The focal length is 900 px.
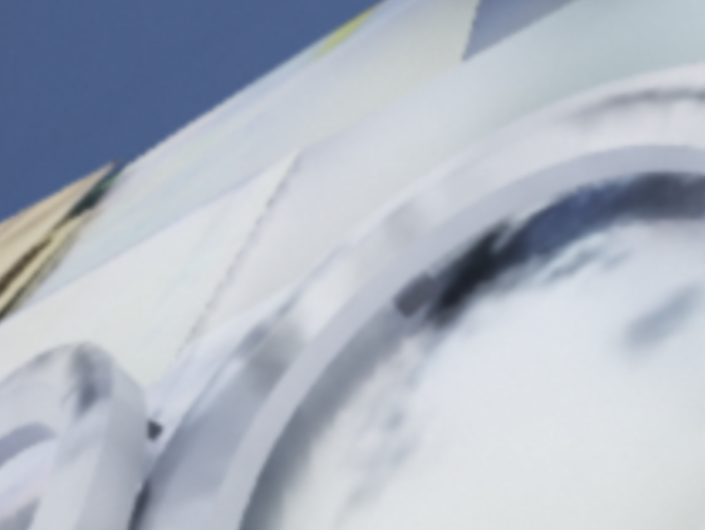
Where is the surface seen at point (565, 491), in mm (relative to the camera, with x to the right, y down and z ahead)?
(19, 20, 82)

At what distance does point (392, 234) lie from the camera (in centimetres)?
11.7

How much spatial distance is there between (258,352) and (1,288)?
23.3 centimetres

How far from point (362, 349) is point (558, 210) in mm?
32

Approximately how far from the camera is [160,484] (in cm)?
10.4

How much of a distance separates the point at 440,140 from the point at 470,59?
3.6cm

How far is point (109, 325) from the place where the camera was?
21.3cm

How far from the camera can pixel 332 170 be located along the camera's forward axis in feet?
0.666

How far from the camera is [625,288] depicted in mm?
98

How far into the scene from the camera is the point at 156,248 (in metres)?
0.240

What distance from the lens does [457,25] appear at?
0.758 feet

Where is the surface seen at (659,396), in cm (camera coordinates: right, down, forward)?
(2.8, 1.2, 8.3)

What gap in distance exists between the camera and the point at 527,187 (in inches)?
4.32

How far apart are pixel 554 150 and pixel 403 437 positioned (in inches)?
1.48
